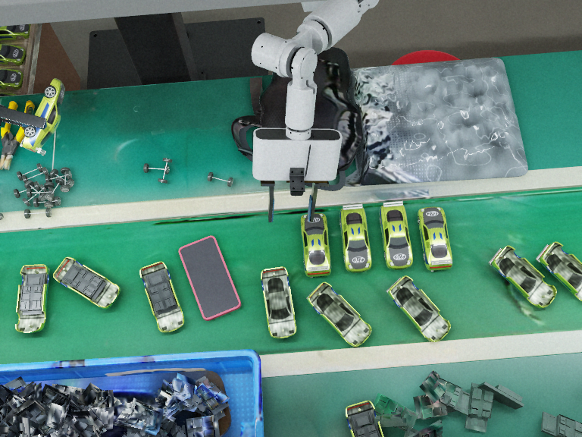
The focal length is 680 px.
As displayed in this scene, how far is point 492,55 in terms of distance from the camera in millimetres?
2456

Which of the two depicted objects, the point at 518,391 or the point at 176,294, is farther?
the point at 176,294

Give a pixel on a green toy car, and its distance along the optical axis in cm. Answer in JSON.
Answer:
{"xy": [398, 238], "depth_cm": 137.0}

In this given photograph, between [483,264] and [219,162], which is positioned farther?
[219,162]

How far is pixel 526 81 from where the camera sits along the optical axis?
5.038 ft

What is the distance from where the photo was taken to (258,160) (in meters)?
1.245

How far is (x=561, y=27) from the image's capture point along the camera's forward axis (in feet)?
8.182

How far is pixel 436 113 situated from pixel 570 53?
0.380 metres

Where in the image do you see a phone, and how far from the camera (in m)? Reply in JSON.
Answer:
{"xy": [215, 281], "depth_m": 1.376}

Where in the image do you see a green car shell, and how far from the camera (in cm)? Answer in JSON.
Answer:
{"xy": [553, 252], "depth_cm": 136.0}

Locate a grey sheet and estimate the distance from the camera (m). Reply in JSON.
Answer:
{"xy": [423, 143], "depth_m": 1.437}

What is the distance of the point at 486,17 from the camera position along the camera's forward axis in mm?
2521

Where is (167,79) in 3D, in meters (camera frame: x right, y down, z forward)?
(-0.342, -0.384, 1.868)

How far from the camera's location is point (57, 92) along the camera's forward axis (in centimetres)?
120.8

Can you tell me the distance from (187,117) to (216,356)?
0.567 metres

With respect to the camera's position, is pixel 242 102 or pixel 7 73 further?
pixel 7 73

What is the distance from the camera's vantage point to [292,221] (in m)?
1.432

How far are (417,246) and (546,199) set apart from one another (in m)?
0.299

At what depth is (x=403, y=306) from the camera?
1343 mm

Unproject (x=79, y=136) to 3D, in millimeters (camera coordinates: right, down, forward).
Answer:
(-476, -185, 1518)

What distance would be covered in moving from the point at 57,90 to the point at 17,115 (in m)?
0.081
